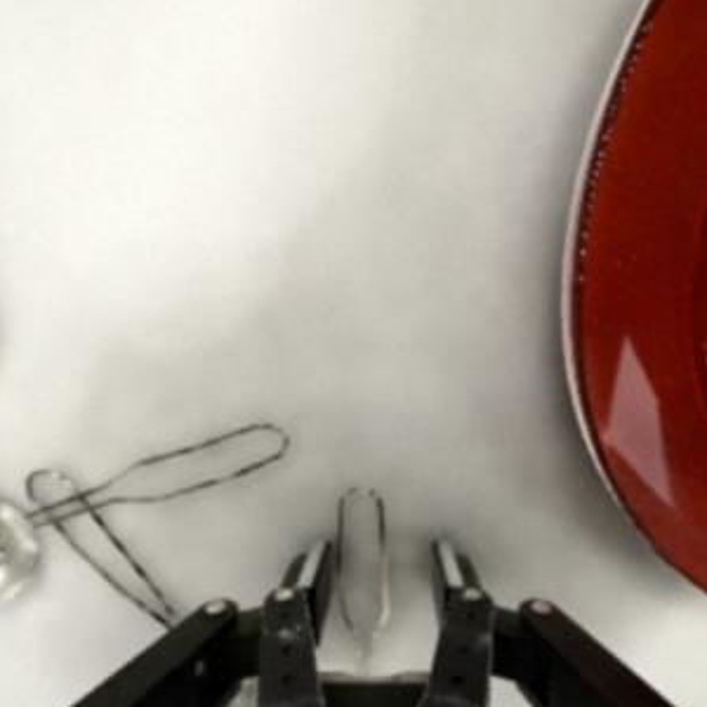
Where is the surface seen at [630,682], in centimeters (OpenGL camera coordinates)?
(6.1, -7.3, -7.8)

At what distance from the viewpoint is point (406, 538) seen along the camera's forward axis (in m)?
0.160

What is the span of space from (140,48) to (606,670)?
206 millimetres

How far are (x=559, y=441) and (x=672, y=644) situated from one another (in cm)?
11.4

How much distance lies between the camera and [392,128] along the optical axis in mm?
141

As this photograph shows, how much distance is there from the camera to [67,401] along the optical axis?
16.2cm

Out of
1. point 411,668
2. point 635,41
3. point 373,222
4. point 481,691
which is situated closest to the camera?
point 481,691

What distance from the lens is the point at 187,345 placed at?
156 millimetres

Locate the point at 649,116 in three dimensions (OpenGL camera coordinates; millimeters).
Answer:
(72, 55, -105)

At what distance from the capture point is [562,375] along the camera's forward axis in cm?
14.6

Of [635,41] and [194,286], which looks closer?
[635,41]

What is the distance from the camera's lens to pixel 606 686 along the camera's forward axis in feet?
0.254

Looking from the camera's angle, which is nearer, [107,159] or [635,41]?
[635,41]

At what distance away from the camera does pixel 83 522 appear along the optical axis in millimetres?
169

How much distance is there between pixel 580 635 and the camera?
0.094 metres

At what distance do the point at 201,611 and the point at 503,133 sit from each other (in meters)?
0.166

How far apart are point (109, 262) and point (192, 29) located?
7.2 cm

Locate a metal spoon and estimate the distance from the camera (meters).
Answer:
[22, 547], 0.169 meters
